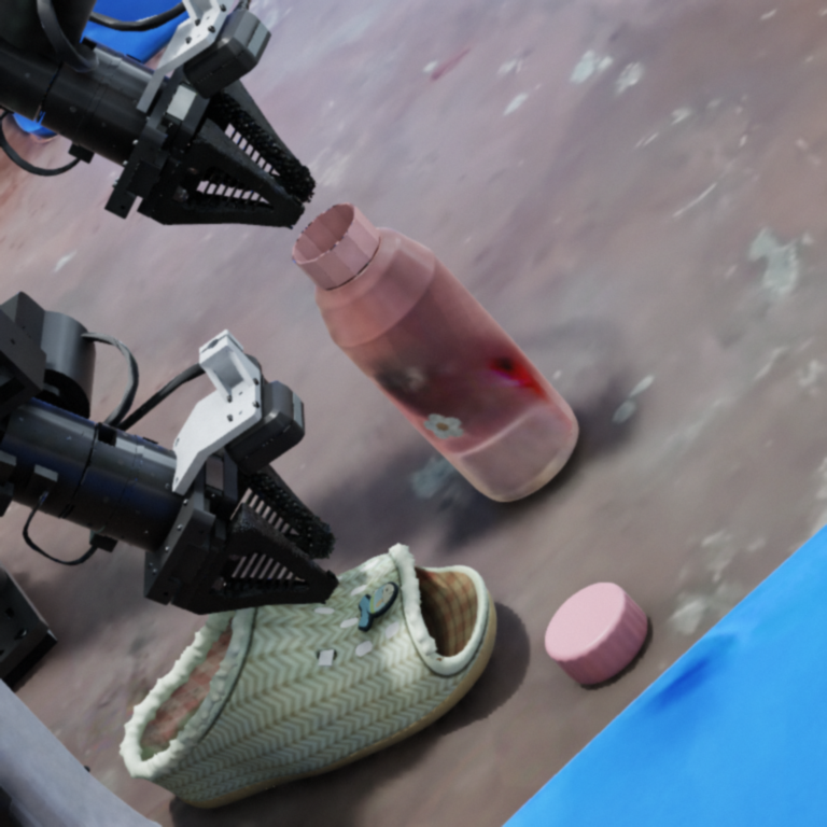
1. how wide would u say the pink bottle seen at (404, 344) is
No need to be exact. Spell it out.
Eight centimetres
2. What is the real-world size of the pink bottle seen at (404, 344) at its longest? No need to be exact. Spell it out.
Twenty-one centimetres
3. How far away does the pink bottle seen at (404, 344) sit from the point where this was shot? No need to be exact. Spell it out.
One hundred eighty-three centimetres
